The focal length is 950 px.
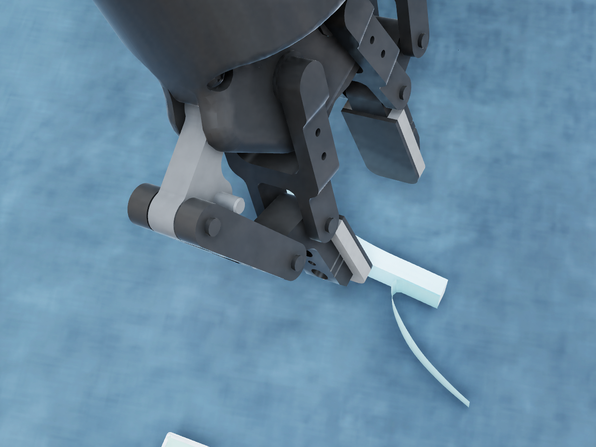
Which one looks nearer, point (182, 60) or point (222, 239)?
point (182, 60)

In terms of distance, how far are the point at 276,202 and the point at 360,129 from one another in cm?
5.2

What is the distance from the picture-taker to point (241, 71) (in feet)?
0.805

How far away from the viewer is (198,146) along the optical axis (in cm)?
25.2

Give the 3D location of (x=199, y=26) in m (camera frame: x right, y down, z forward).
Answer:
(-0.023, -0.045, 0.219)

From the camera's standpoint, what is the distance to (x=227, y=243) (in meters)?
0.258

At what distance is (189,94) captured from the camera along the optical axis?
0.244 metres

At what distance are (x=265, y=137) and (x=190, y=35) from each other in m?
0.048

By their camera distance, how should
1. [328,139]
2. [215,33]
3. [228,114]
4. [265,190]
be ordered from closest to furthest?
[215,33]
[228,114]
[328,139]
[265,190]

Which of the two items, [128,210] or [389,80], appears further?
[389,80]

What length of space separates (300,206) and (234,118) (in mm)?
52

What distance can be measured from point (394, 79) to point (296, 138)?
59 mm

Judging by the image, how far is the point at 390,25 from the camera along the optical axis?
0.322m

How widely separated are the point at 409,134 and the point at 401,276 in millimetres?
56

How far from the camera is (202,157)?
9.91 inches

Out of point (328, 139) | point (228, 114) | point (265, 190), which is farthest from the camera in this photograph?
point (265, 190)

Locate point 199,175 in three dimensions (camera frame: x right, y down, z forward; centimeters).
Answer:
(-2.6, -1.3, 25.3)

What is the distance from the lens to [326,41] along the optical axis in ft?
0.902

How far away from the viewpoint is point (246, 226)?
263 millimetres

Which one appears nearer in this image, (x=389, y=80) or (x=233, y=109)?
(x=233, y=109)

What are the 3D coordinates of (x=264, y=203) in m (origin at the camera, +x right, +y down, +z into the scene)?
(-0.011, -0.006, 0.303)

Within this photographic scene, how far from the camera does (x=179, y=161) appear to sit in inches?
9.99

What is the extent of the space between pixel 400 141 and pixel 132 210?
11.3cm
